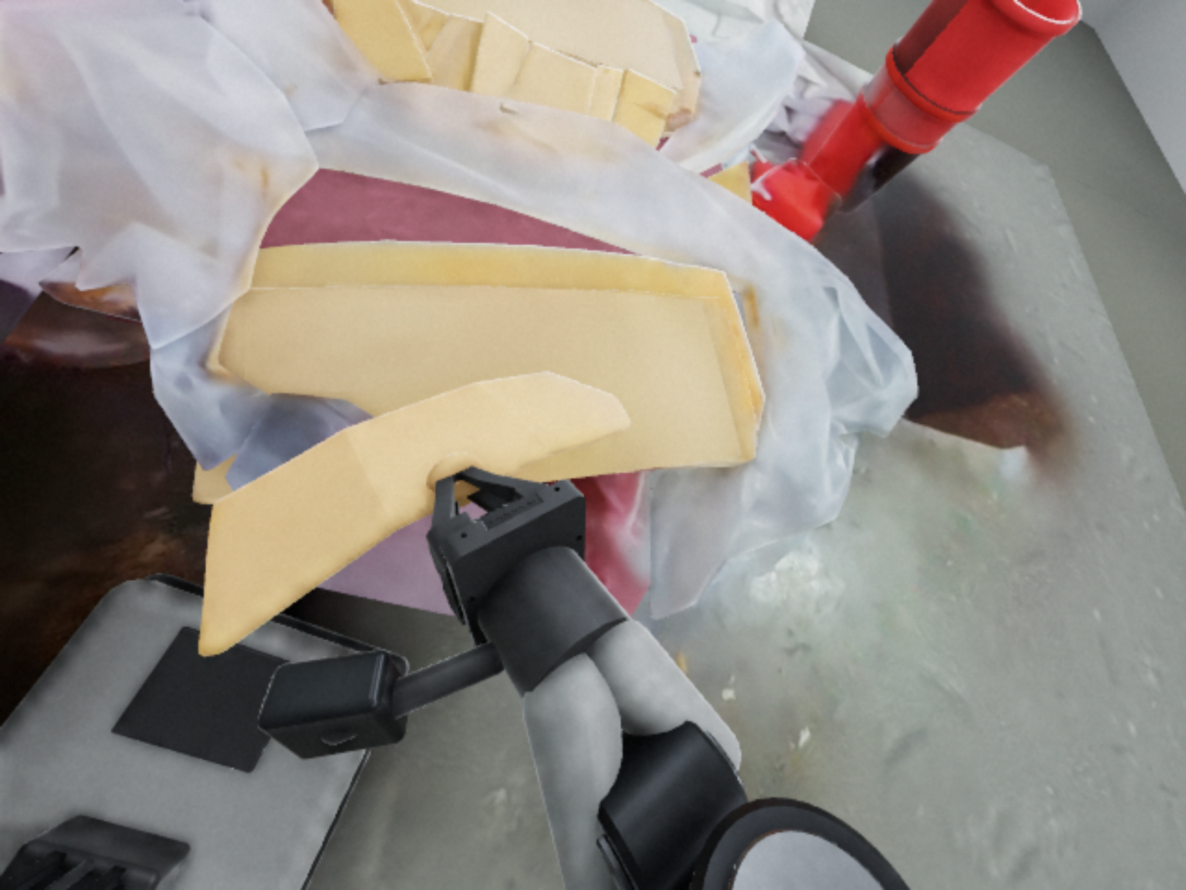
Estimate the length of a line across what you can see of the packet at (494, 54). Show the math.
Real span ≈ 7.7 cm
Endpoints: (478, 51), (522, 61)
Apparent span = √((522 - 478)² + (61 - 51)²) = 45 px
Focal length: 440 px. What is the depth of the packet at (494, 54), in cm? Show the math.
Distance from the camera = focal length · real span / apparent span = 440 · 7.7 / 45 = 75.3 cm
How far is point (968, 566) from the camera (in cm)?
149.4
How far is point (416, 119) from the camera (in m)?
0.658
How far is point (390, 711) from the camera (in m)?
0.169
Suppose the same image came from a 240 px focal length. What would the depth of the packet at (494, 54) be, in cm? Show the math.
Distance from the camera = focal length · real span / apparent span = 240 · 7.7 / 45 = 41.1 cm
